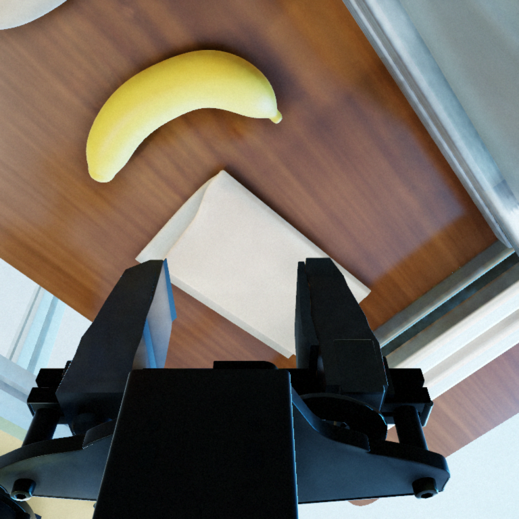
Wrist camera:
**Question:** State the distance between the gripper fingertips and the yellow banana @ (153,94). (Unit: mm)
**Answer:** around 88 mm

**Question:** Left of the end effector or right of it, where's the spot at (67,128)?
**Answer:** left

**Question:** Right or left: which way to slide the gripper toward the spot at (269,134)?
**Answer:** right

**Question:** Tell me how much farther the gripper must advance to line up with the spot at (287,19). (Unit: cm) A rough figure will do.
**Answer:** around 11 cm

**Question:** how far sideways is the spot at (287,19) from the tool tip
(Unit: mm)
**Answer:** 21 mm right

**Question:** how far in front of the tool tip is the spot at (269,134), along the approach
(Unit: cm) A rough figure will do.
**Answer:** around 10 cm

